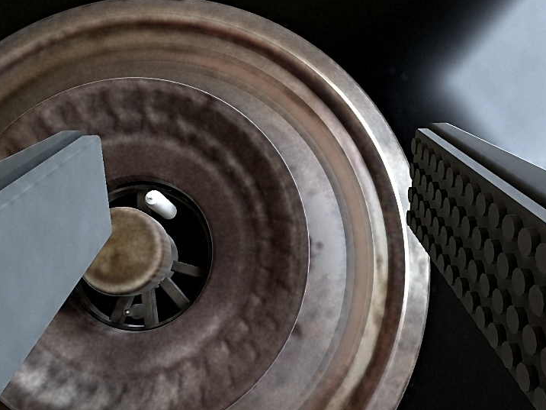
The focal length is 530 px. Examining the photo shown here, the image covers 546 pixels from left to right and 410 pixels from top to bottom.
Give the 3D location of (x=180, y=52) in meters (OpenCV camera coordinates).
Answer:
(-0.037, -0.061, 0.212)

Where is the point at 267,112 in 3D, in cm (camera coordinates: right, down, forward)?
(-0.2, -3.7, 21.1)

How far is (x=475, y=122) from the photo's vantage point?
0.693 feet

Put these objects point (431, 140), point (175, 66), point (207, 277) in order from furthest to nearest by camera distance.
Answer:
point (175, 66) → point (207, 277) → point (431, 140)

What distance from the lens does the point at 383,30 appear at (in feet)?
0.714

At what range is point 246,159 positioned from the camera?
182 millimetres

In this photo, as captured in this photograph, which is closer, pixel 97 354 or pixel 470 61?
pixel 97 354

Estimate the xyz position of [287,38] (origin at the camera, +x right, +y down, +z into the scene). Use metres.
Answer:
(0.006, -0.066, 0.211)

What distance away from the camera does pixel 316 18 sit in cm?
21.9

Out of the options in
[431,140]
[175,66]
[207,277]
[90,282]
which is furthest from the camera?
[175,66]

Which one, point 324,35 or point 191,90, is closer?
point 191,90

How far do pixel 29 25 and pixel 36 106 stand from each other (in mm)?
54

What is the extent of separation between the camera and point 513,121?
211 mm

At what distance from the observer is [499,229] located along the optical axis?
0.066 m

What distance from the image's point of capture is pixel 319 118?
8.11 inches

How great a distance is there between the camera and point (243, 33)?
20.8 centimetres

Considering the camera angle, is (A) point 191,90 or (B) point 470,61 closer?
(A) point 191,90

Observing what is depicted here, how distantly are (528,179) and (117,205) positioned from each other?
0.166 metres

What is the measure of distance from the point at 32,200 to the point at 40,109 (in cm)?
12.5

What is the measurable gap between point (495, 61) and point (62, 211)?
19.2 cm

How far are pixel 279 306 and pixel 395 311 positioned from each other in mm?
46

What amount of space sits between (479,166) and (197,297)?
0.415 ft

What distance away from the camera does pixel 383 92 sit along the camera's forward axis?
8.39 inches
